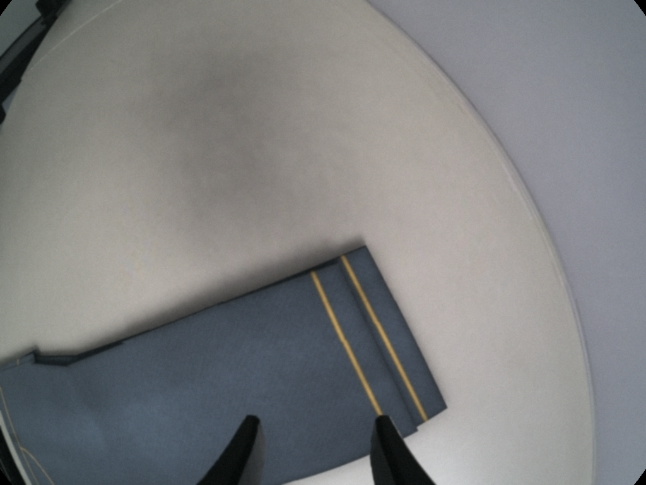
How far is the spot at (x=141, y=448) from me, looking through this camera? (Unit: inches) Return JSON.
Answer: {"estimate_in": 4.8}
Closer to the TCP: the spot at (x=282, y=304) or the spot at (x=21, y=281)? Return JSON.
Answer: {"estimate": "spot at (x=282, y=304)"}
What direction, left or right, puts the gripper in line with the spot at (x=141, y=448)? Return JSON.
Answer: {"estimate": "left"}
